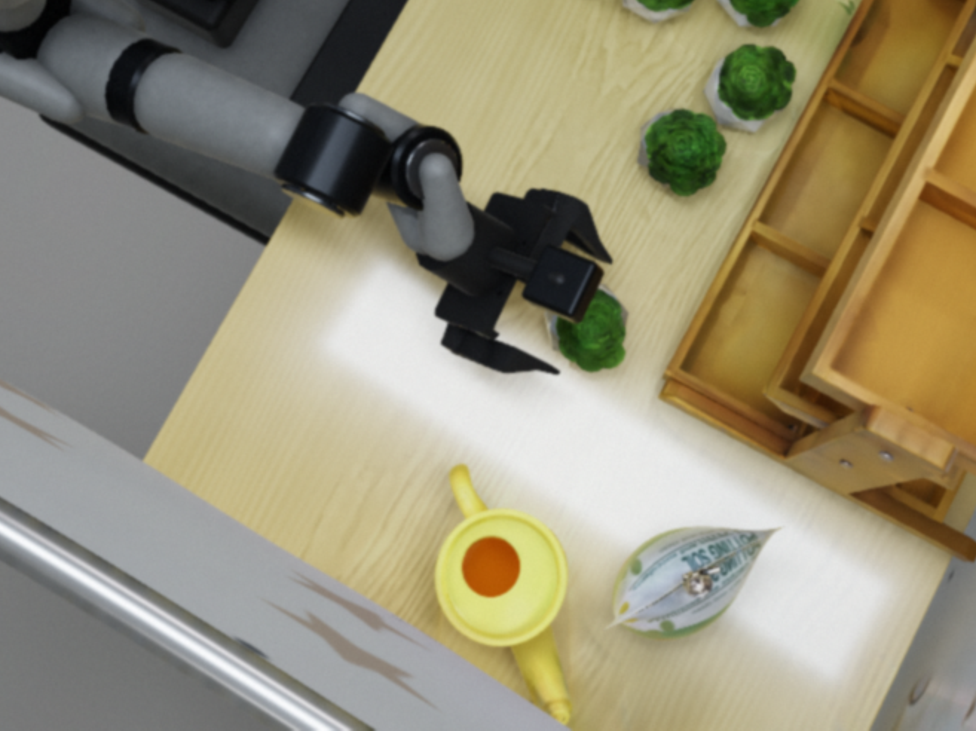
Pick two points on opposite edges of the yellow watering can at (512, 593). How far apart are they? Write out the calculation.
Actual size ≈ 9.2 cm
Edges: (436, 596), (565, 592)
Size in the image = sqrt((565 - 436)^2 + (596 - 592)^2) = 129 px
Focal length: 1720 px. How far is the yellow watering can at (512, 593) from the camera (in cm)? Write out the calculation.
Depth = focal length * actual size / size in the image = 1720 * 9.2 / 129 = 122.7 cm
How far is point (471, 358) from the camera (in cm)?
123.1
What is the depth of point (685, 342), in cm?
133.2
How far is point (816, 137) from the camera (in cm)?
141.1
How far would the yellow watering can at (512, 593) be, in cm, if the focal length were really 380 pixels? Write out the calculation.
Depth = focal length * actual size / size in the image = 380 * 9.2 / 129 = 27.1 cm
